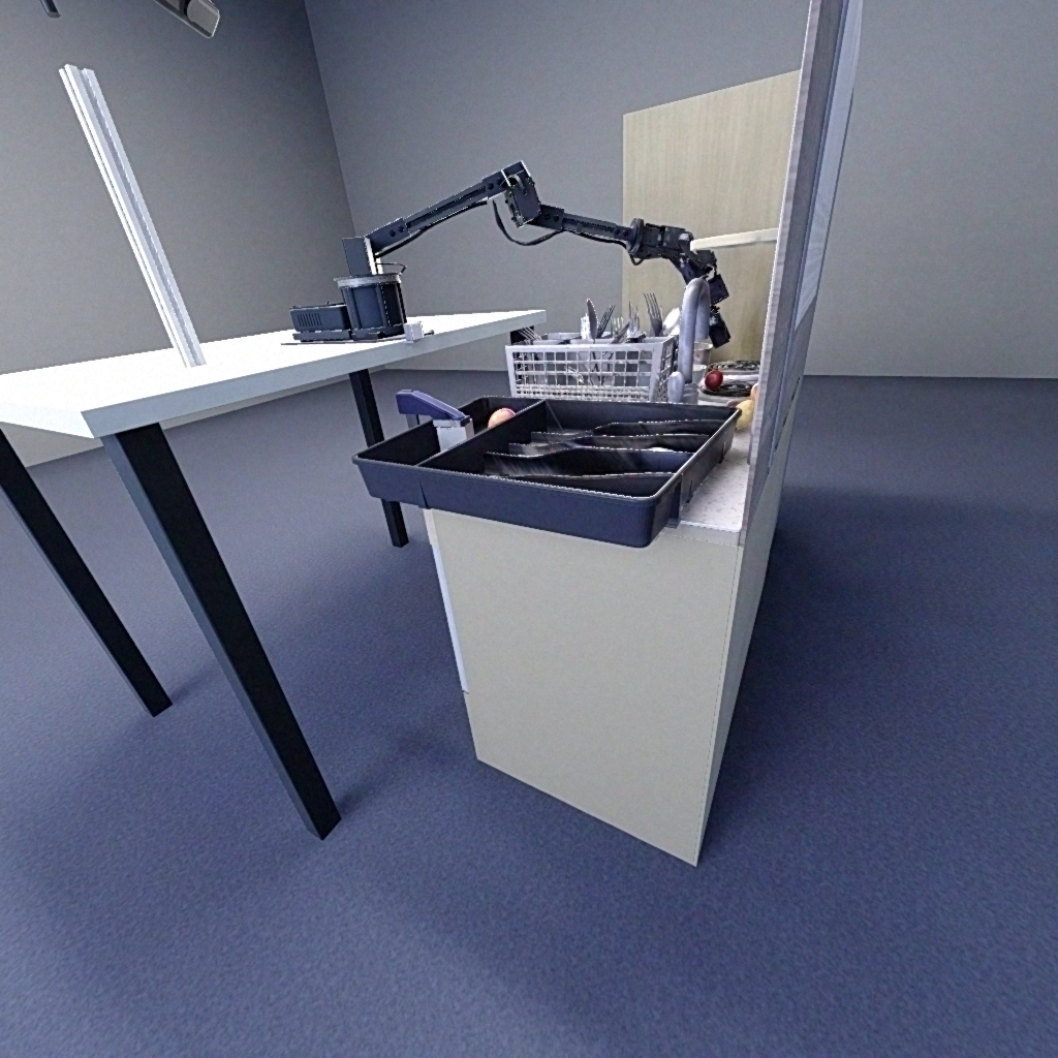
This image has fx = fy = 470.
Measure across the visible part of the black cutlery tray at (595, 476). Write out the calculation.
Actual size ≈ 39.3 cm
Edges: (352, 456), (704, 478)
Size in pixels = √((704 - 352)² + (478 - 456)²) = 353 px
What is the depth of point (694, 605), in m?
0.488
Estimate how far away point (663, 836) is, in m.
0.694
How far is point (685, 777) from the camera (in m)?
0.613
